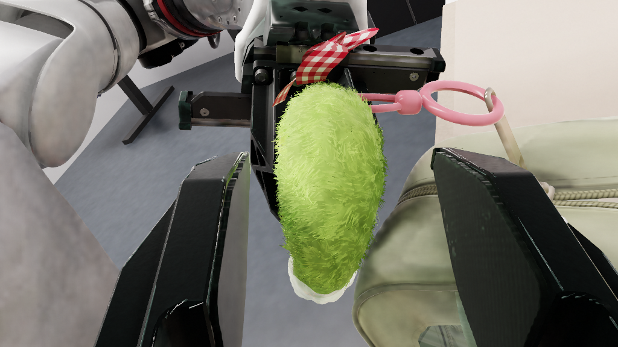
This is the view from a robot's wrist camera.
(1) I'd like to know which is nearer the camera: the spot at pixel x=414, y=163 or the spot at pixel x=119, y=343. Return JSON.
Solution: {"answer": "spot at pixel x=119, y=343"}
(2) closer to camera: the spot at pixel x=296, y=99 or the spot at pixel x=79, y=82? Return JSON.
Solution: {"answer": "spot at pixel x=296, y=99"}
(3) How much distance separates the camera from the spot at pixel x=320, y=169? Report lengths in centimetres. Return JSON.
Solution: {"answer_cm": 9.4}
